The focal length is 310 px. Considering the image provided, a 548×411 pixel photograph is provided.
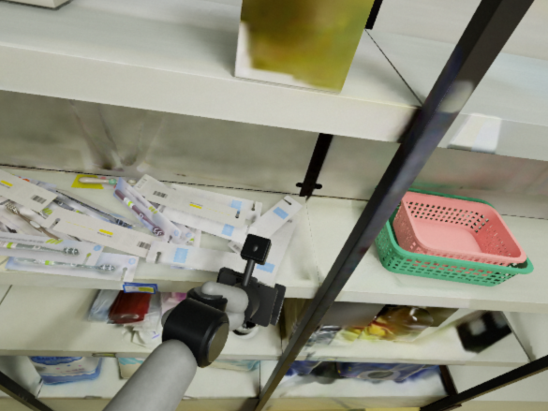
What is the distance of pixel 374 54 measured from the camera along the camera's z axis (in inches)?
19.14

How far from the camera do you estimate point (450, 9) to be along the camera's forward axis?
0.576 m

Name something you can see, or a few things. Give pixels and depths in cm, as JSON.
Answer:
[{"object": "green plastic basket", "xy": [395, 261], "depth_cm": 72.2}, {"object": "pink basket", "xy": [455, 236], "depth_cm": 87.7}]

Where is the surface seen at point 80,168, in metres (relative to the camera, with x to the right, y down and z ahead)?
(-0.508, -0.096, 0.787)

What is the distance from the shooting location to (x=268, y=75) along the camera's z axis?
341mm

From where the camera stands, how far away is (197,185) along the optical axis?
0.851 metres

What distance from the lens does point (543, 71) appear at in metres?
0.582

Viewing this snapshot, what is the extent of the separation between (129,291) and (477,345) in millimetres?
1196

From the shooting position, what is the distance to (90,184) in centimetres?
77.3

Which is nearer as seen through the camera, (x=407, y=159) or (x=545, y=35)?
(x=407, y=159)

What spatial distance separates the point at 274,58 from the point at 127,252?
0.511 m

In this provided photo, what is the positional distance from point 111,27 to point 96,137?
41.2 cm

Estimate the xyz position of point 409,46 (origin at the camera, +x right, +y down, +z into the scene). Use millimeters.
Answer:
(239, -282, 550)

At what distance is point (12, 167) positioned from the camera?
0.771 m

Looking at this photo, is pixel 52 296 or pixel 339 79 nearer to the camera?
pixel 339 79

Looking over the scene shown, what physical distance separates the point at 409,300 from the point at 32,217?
0.875 m

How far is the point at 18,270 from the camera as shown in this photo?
0.580 meters

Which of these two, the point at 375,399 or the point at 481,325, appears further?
the point at 375,399
